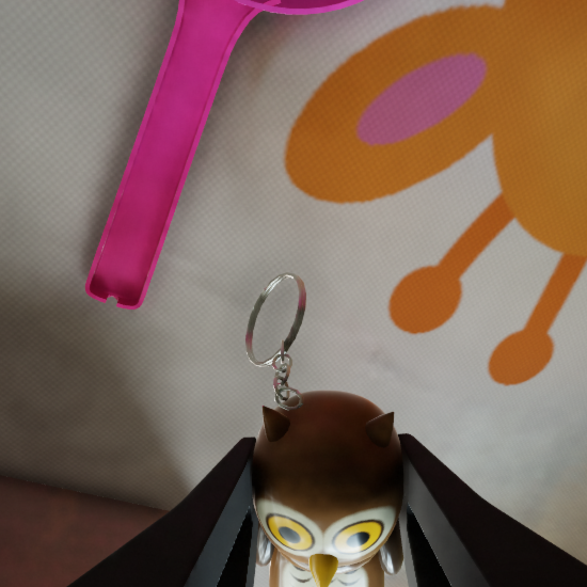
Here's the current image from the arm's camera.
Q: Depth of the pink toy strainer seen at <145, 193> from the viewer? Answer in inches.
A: The depth is 5.4 inches.
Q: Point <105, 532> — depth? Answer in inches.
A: Maybe 6.9 inches.
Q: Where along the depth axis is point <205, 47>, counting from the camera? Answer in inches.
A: Somewhere near 4.9 inches.
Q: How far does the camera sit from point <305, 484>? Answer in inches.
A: Roughly 3.6 inches from the viewpoint.
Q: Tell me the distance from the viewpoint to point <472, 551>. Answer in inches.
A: Point <472, 551> sits about 2.4 inches away.
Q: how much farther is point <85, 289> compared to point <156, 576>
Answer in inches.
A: Close to 3.4 inches.
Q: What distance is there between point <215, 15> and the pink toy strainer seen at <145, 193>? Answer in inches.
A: I get 1.8 inches.
